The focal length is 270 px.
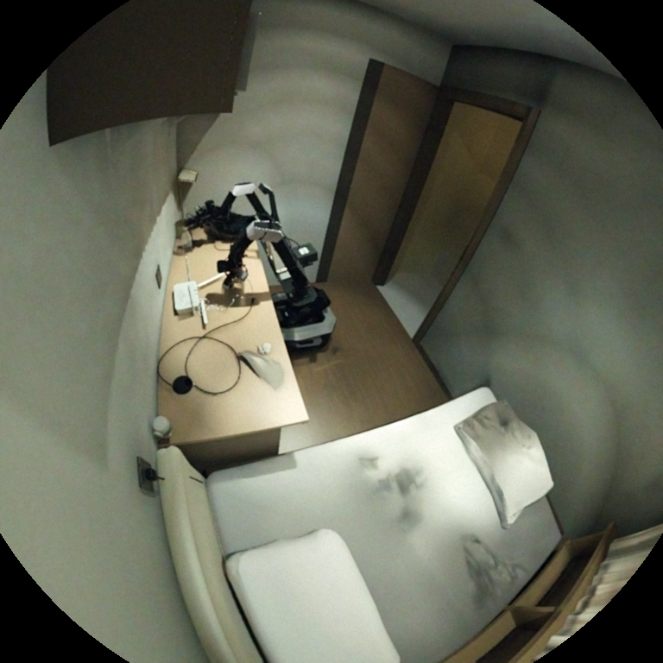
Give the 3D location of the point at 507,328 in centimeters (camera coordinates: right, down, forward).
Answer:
(113.8, -2.0, 147.5)

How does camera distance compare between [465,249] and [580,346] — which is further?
[465,249]

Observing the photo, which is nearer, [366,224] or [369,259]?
[366,224]

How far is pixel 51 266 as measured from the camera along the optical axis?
0.263 metres

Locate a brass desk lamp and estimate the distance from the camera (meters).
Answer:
[179,226], 1.465 meters

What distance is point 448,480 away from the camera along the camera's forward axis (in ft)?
3.597

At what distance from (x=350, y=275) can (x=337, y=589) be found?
8.705 ft

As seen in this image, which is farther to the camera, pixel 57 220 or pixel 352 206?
pixel 352 206

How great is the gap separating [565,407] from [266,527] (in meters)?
1.667

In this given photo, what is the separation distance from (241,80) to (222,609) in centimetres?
126.2

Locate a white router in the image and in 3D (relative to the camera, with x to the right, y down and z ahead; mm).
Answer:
(184,296), at (-714, -170, 1156)

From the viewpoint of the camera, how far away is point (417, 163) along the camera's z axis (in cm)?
191.8

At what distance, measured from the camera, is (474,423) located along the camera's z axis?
125.2 centimetres

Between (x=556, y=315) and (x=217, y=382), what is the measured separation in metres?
1.740

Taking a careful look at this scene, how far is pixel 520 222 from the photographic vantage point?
1.245 metres

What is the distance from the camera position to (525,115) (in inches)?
36.33

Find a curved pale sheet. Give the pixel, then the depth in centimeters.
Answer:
(273, 375), 101.0 centimeters

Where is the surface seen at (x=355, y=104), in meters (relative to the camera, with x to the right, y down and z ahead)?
(0.173, -1.660, 1.451)

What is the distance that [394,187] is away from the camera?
2131 millimetres

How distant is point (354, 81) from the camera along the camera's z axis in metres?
1.303
